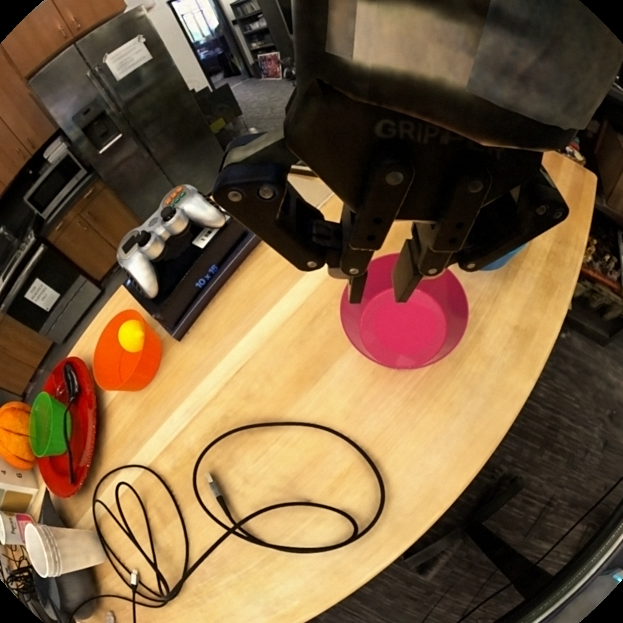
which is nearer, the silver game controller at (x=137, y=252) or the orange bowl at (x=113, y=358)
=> silver game controller
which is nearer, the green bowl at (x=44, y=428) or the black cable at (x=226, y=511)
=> black cable
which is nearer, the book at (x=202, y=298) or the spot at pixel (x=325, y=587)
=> spot at pixel (x=325, y=587)
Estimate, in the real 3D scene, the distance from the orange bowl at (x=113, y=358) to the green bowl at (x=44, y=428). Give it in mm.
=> 259
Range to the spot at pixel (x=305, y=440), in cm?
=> 25.8
